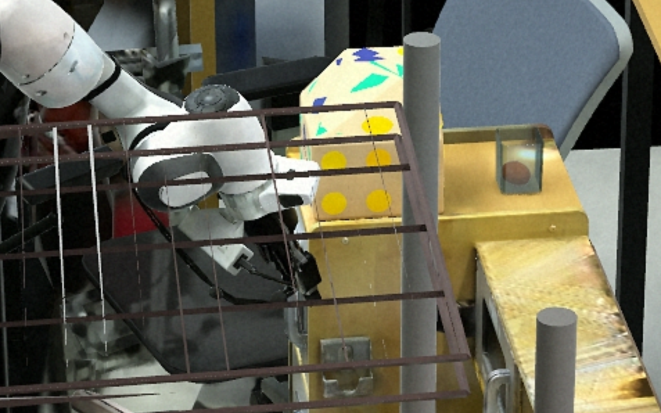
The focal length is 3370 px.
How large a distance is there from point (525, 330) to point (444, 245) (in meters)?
0.27

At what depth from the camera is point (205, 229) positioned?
437.3 cm

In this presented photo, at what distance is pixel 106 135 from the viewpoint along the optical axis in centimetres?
434.8

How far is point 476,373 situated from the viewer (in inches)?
183.95

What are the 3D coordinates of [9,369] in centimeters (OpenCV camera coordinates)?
(-60.0, 30.4, 629.3)

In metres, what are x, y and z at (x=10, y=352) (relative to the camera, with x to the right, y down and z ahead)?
(-0.603, 0.275, 6.350)

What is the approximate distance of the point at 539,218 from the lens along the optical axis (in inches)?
180.19

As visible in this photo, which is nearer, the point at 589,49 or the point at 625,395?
the point at 625,395

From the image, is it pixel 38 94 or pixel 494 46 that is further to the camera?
pixel 494 46

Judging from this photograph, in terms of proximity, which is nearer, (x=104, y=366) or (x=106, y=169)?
(x=106, y=169)

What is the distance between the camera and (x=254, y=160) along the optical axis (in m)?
4.31

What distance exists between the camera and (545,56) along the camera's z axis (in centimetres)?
553.9

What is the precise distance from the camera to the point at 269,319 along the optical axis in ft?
17.83

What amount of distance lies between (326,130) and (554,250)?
1.144 ft

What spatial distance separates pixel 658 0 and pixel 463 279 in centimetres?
104.0

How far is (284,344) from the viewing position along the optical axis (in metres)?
5.37

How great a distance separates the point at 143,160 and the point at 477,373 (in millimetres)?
619

